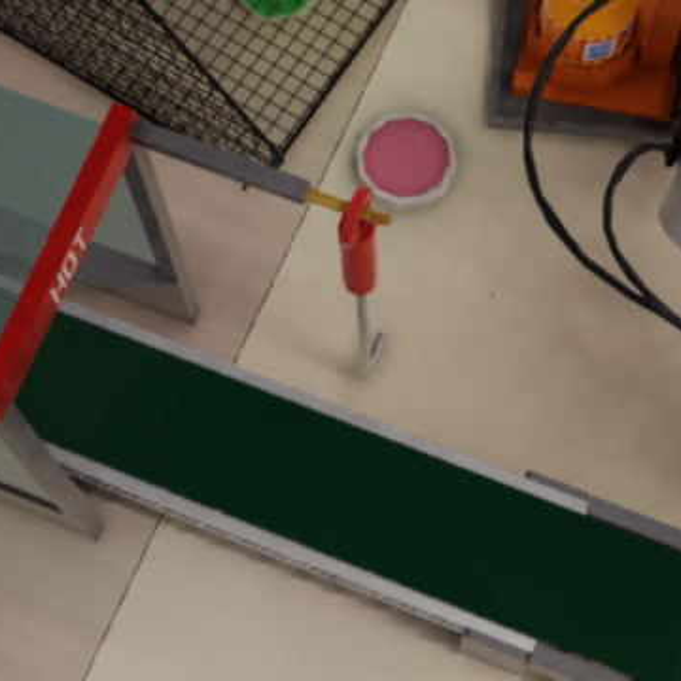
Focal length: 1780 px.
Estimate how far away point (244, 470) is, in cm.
107.3
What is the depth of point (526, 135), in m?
1.023
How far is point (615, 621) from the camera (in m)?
1.036
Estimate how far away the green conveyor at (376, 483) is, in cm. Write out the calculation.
Real size ≈ 10.1 cm
Edge pixels: (338, 584), (398, 427)
Apparent size = √((398 - 338)² + (584 - 427)²) = 168 px
Distance from the camera = focal length · real size / apparent size = 1780 · 10.1 / 168 = 107.0 cm
